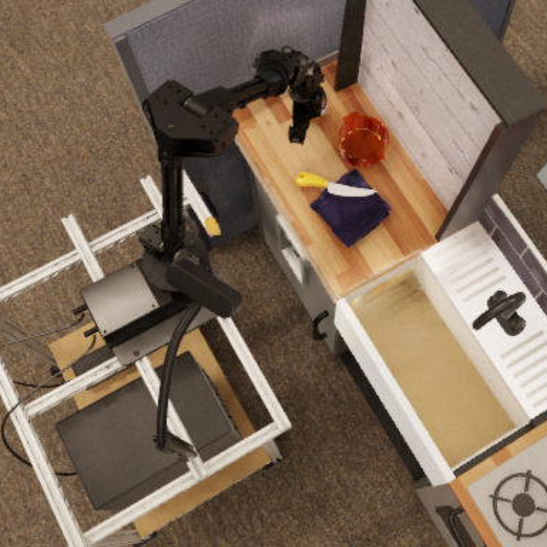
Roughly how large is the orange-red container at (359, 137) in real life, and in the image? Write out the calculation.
Actual size: about 9.1 cm
Edge pixels: (355, 166), (370, 117)
Apparent size = sqrt((370 - 355)^2 + (166 - 117)^2) = 51 px
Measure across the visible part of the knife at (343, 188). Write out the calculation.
Actual size: about 13.0 cm
Edge pixels: (296, 177), (371, 195)
Apparent size = sqrt((371 - 296)^2 + (195 - 177)^2) = 77 px
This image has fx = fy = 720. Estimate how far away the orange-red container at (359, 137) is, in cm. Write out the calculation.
Depth = focal length * actual size / apparent size = 720 * 9.1 / 51 = 128.5 cm
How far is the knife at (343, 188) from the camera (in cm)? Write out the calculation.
Depth = focal length * actual size / apparent size = 720 * 13.0 / 77 = 121.6 cm
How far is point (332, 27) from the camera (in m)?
1.301
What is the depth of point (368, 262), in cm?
120.2
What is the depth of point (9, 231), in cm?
176.2
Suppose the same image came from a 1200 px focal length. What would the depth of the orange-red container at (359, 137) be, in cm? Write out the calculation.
Depth = focal length * actual size / apparent size = 1200 * 9.1 / 51 = 214.1 cm
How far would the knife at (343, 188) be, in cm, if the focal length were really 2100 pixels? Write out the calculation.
Depth = focal length * actual size / apparent size = 2100 * 13.0 / 77 = 354.5 cm
